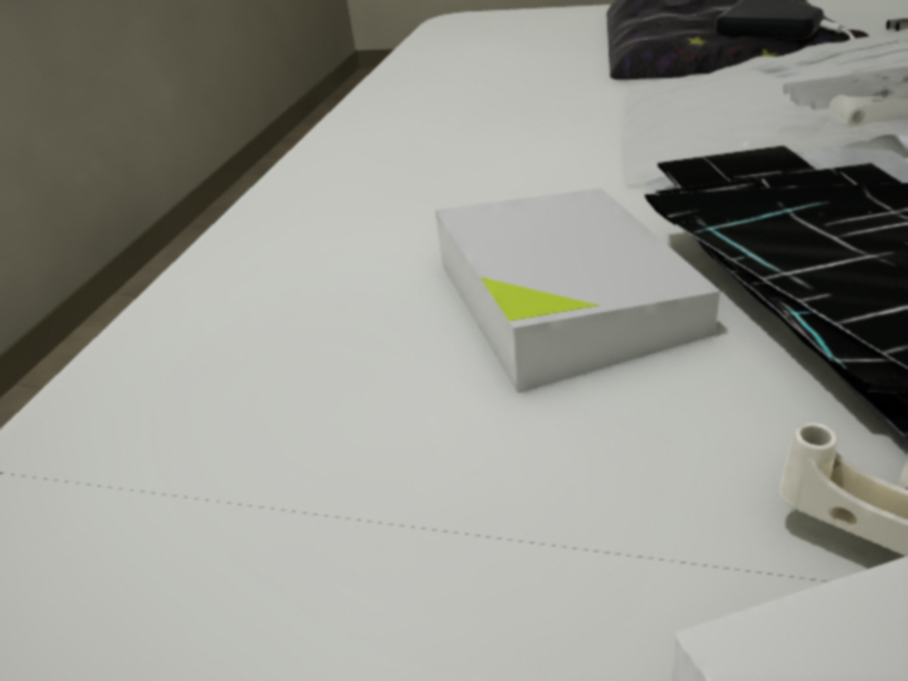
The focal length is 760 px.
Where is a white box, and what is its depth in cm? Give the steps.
Pixel: (549, 288)
Edges: (465, 305), (668, 245)
Apparent span = sqrt((668 - 465)**2 + (305 - 245)**2) = 212 px
Actual span ~ 12.2 cm
Distance = focal length * actual span / apparent span = 760 * 12.2 / 212 = 43.7 cm
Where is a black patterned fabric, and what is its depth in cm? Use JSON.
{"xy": [822, 251], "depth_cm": 41.3}
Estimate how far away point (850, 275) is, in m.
0.391
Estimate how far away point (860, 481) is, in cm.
28.6
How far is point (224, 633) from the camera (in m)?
0.297
